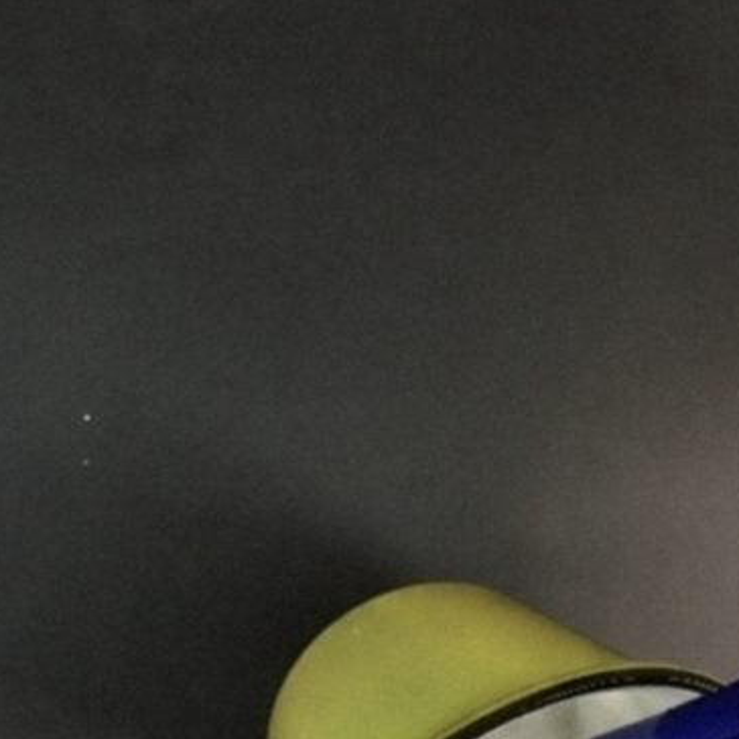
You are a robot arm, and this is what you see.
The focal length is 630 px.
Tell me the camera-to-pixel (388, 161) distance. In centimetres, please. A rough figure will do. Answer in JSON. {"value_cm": 19}
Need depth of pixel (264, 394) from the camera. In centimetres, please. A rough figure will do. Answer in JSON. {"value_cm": 18}
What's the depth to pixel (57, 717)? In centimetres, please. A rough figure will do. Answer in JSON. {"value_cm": 16}
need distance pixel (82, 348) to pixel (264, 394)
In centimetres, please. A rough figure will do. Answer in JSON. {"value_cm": 6}
